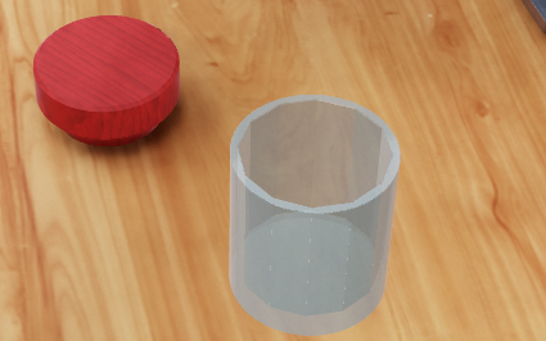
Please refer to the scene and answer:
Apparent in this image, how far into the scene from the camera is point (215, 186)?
0.625 meters

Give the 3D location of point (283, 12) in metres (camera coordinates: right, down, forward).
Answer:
(0.005, -0.072, 0.704)

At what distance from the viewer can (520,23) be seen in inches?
27.63

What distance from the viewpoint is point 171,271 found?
1.942ft

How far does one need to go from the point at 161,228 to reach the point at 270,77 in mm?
100

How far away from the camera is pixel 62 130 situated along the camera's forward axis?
646 mm

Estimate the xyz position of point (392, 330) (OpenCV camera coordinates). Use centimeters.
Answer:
(4.4, 5.9, 57.4)

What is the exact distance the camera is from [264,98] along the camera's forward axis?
663 millimetres

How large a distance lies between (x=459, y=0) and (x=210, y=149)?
149 mm

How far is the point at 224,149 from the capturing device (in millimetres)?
640

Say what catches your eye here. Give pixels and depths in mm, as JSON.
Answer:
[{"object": "stopper", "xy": [105, 81], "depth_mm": 625}, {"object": "clear cylindrical container", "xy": [301, 191], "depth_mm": 597}]

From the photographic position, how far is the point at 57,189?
621mm

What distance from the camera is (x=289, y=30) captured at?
0.695 m

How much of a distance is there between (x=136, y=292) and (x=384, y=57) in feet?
0.560

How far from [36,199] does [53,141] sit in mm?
33
